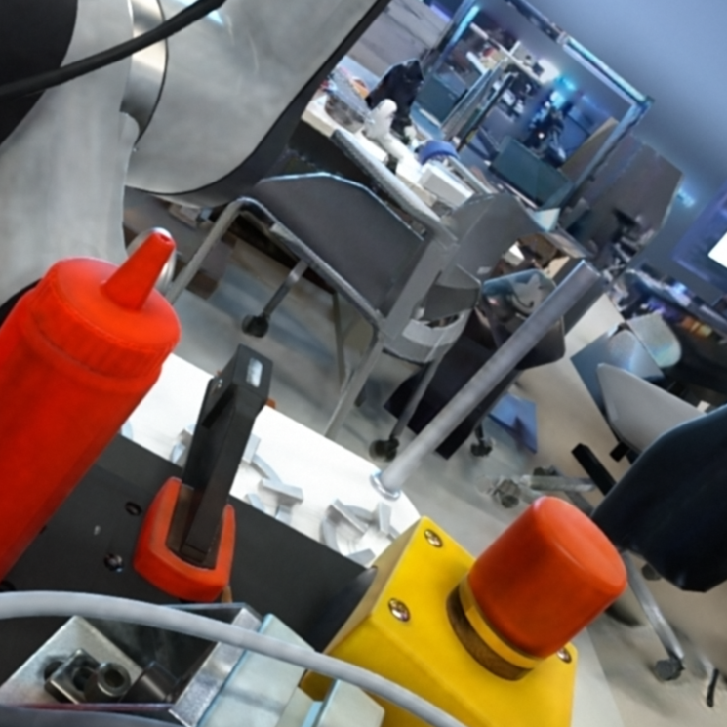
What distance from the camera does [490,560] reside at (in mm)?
253

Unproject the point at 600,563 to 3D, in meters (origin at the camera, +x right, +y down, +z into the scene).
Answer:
(0.070, 0.058, 0.242)

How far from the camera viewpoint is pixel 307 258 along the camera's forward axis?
1.514 metres

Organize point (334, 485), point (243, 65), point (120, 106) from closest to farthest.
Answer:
point (120, 106), point (243, 65), point (334, 485)

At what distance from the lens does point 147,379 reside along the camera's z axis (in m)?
0.185

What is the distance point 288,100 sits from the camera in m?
0.408

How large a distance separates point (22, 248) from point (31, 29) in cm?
8.1

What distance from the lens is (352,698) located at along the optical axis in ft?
0.696

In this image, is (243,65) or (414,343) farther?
(414,343)

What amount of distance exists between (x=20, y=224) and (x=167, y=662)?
186 mm

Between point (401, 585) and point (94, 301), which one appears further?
point (401, 585)

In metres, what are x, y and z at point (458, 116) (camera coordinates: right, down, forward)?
(0.254, -0.663, 2.173)

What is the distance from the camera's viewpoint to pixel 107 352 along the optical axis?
17.2 cm

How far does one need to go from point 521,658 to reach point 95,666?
0.391 feet

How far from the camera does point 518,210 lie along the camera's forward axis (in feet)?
5.711

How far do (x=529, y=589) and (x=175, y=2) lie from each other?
286 millimetres

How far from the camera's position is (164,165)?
14.93 inches
